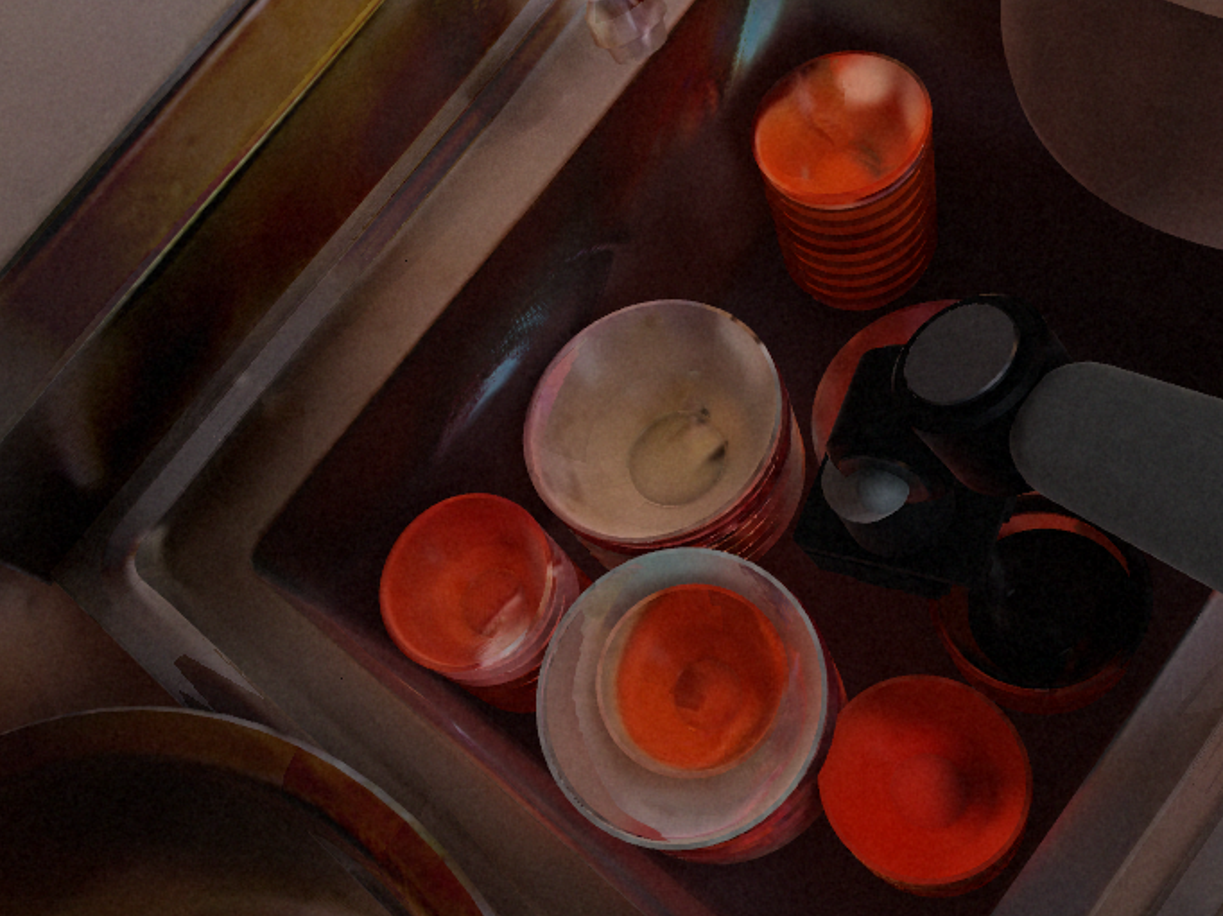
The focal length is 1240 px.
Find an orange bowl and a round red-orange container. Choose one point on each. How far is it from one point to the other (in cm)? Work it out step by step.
Orange bowl: at (678, 691), depth ≈ 74.6 cm
Round red-orange container: at (938, 789), depth ≈ 69.7 cm
Offset across the image ≈ 15.1 cm
Depth offset = 74.6 - 69.7 = 4.9 cm
Straight-line distance = √(offset across the image² + depth offset²) = √(15.1² + 4.9²) = 15.9 cm
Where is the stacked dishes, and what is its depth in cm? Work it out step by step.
Location: (644, 465)
Edge pixels: (652, 301), (652, 541)
Apparent size = 541 - 301 = 240 px
True size ≈ 15.5 cm
Distance from the camera = focal length · true size / apparent size = 1240 · 15.5 / 240 = 80.1 cm
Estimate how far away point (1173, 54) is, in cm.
47.0
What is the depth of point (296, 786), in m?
0.57
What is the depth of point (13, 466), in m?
0.64
